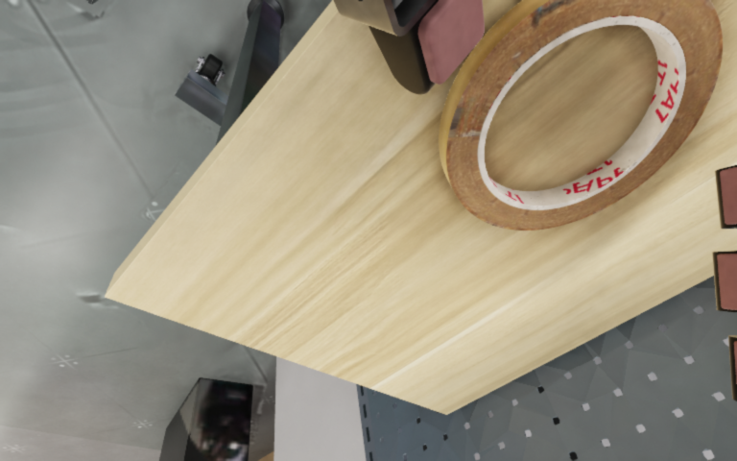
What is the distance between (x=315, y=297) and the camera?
221 millimetres

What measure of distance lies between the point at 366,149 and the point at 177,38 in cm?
68.1

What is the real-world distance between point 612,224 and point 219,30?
69.7 centimetres

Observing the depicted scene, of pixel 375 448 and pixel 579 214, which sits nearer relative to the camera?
pixel 579 214

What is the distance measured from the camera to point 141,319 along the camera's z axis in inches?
45.17

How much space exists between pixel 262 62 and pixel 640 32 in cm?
40.2

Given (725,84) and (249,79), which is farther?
(249,79)

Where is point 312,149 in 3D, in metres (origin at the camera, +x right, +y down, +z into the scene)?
(-0.023, -0.033, 0.159)

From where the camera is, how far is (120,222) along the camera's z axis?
0.913 metres

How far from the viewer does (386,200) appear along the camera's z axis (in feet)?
0.598

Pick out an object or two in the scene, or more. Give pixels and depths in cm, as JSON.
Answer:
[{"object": "tan brown tape", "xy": [684, 70], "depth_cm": 14.6}]

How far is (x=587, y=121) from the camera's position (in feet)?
0.557

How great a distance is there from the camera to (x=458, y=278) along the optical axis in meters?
0.229

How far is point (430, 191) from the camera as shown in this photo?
183 mm

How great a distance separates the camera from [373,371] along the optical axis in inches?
11.29

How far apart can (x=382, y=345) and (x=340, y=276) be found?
0.078 m

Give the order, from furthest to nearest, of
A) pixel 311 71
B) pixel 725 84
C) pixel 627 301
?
pixel 627 301
pixel 725 84
pixel 311 71

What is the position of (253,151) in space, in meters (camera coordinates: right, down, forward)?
(-0.045, -0.031, 0.156)
